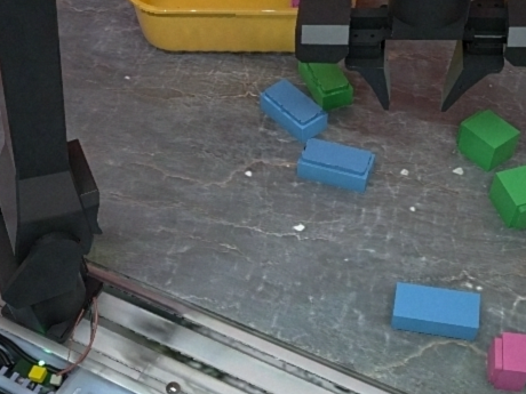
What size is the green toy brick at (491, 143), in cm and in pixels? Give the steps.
Actual span ≈ 5.5 cm
Endpoints: (463, 121), (510, 157)
Apparent span = √((510 − 463)² + (157 − 121)²) = 59 px
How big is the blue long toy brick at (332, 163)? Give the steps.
Actual span ≈ 6.5 cm
Endpoints: (300, 155), (371, 173)
Apparent span = √((371 − 300)² + (173 − 155)²) = 73 px
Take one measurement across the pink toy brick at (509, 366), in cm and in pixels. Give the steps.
Actual span ≈ 4.4 cm
Endpoints: (509, 332), (509, 390)
Apparent span = 390 − 332 = 58 px
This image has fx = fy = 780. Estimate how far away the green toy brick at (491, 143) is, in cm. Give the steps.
Depth = focal length × actual span / apparent span = 780 × 5.5 / 59 = 72.7 cm
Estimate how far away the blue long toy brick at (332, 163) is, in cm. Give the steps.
Depth = focal length × actual span / apparent span = 780 × 6.5 / 73 = 69.5 cm
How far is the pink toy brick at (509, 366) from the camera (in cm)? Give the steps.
Depth = focal length × actual span / apparent span = 780 × 4.4 / 58 = 59.2 cm
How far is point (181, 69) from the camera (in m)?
0.815
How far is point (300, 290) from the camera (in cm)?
64.6
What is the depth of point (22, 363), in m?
0.633
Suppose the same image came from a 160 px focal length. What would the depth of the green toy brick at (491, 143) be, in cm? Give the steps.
Depth = focal length × actual span / apparent span = 160 × 5.5 / 59 = 14.9 cm
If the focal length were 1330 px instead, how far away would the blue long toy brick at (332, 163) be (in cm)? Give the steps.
Depth = focal length × actual span / apparent span = 1330 × 6.5 / 73 = 118.4 cm
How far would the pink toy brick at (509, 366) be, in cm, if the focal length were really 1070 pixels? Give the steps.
Depth = focal length × actual span / apparent span = 1070 × 4.4 / 58 = 81.2 cm
